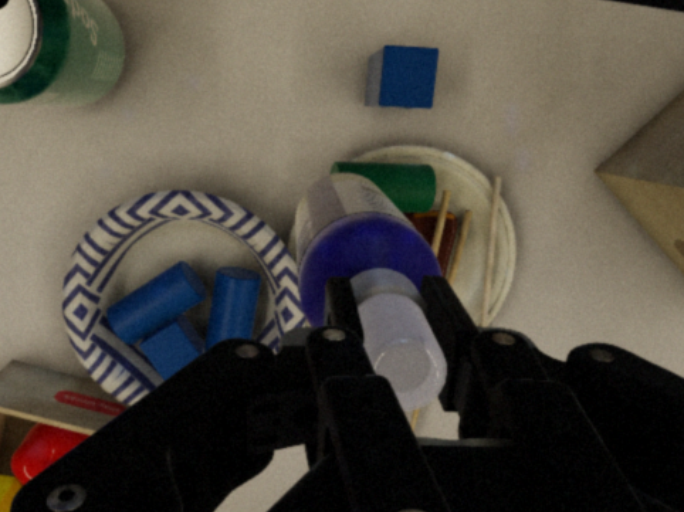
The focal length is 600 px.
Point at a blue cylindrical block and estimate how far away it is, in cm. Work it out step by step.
Pixel: (135, 321)
Opposite edges: (113, 330), (198, 276)
Size in pixels = sqrt((198 - 113)**2 + (330 - 276)**2) = 101 px
Actual size ~ 6.3 cm
Depth = focal length * actual size / size in pixels = 600 * 6.3 / 101 = 37.4 cm
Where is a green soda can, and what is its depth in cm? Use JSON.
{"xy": [27, 24], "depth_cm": 24.3}
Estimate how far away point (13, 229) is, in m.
0.39
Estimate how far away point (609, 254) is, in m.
0.39
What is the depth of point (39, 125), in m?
0.37
